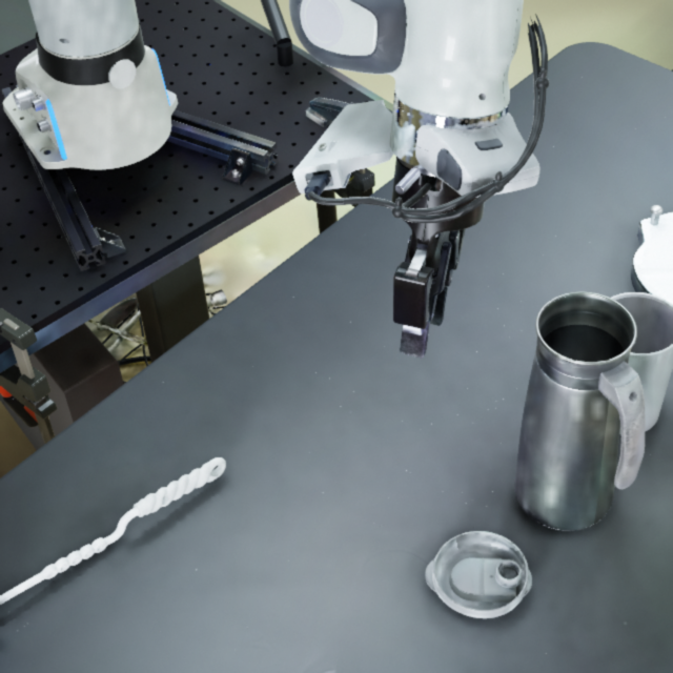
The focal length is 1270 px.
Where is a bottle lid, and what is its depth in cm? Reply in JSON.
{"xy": [482, 576], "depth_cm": 115.2}
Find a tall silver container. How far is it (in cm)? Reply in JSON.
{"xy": [565, 475], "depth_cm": 113.2}
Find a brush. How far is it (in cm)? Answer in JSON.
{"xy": [205, 475], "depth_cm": 122.9}
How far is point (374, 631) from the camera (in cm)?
113.1
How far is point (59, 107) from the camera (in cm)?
140.1
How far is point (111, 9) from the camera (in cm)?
133.3
